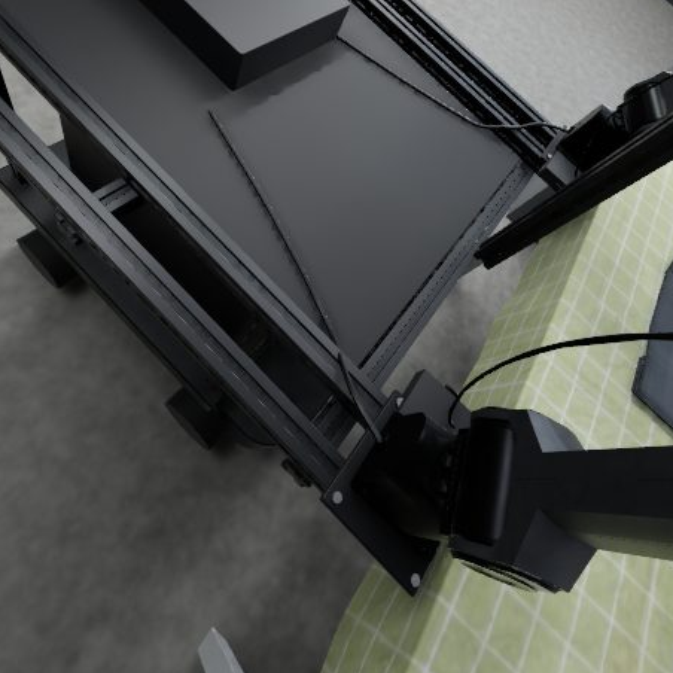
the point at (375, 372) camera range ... 54.9 centimeters
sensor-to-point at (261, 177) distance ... 53.6 centimeters
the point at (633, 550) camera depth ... 27.7 centimeters
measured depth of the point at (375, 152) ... 60.9 centimeters
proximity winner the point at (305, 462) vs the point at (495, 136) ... The point at (305, 462)
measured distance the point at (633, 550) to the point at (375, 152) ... 51.0 centimeters
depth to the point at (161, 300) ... 44.7 centimeters
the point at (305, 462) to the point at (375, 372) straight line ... 13.0 centimeters
